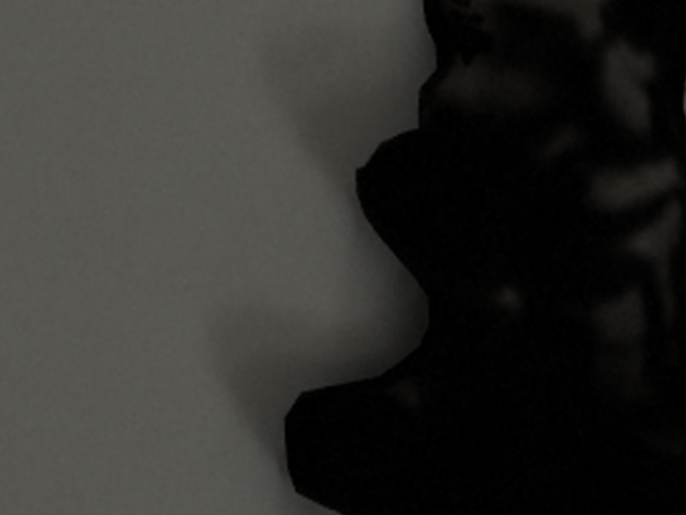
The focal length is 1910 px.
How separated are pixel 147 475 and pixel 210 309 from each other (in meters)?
0.042

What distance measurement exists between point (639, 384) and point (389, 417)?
56mm

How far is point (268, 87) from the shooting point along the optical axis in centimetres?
45.9

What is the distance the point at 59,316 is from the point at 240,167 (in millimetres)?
56

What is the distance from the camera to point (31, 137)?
1.529ft

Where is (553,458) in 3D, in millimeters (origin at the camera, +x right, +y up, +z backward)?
(46, -44, -413)

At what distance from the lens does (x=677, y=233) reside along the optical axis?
0.422 m

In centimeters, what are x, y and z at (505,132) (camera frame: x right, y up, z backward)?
(3.6, 2.8, -42.3)

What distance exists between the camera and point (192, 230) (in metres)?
0.457

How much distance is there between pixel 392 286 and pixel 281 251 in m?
0.028

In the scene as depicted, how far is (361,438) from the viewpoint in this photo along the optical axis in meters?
0.417

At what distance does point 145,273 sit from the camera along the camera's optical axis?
45.7 centimetres

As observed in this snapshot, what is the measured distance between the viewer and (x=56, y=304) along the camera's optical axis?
1.506ft

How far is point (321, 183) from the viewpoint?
1.490 ft

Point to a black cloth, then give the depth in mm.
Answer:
(563,349), 417 mm
